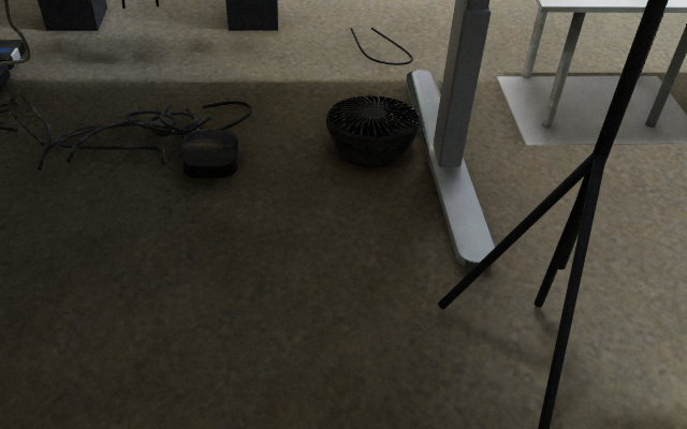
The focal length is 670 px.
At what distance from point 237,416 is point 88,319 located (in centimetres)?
32.9

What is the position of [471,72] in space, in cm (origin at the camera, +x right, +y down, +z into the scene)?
(24.3, -26.9, 127.3)

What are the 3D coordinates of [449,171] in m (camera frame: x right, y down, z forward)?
(0.223, -0.092, 1.422)

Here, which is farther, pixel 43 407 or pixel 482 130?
pixel 482 130

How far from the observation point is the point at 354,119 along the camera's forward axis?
4.771 ft

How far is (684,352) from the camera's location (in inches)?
45.03

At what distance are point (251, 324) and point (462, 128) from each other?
0.577m

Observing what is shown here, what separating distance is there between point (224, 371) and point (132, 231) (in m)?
0.384

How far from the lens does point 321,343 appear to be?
1132 mm

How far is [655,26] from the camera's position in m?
0.820

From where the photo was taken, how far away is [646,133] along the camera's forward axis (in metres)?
1.607

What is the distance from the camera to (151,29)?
1.894 m

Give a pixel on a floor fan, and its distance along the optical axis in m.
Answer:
[371,131], 1.475 m

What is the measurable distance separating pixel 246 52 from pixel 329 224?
2.312 feet

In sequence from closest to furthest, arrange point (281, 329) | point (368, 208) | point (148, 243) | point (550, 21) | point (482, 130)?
point (281, 329)
point (148, 243)
point (368, 208)
point (482, 130)
point (550, 21)

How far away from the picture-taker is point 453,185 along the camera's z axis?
1.389 metres

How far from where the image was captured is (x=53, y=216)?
1334 millimetres

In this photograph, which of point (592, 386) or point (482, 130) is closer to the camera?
point (592, 386)
